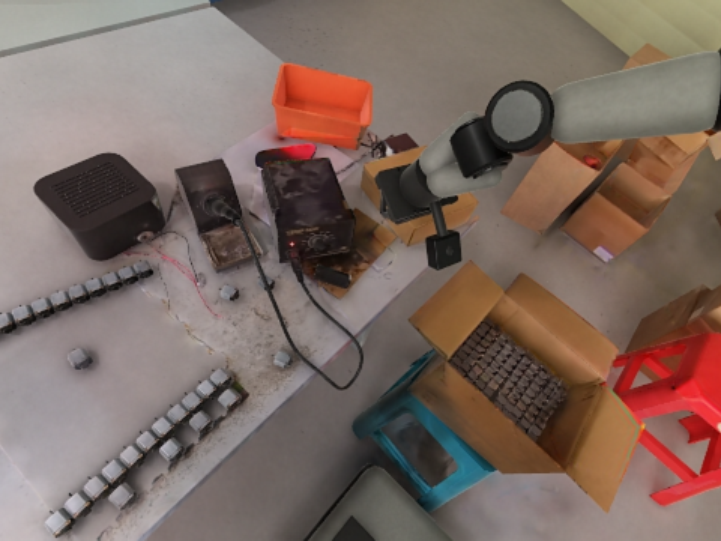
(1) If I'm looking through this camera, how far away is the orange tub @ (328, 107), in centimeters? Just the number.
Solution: 86.3
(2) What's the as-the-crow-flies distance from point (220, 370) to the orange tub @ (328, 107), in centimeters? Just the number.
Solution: 58.7
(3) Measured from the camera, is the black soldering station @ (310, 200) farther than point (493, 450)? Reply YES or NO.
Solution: NO
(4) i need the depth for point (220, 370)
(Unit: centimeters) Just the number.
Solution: 53.1
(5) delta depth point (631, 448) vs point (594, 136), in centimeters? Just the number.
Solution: 39.1
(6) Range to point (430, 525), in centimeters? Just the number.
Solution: 100.5
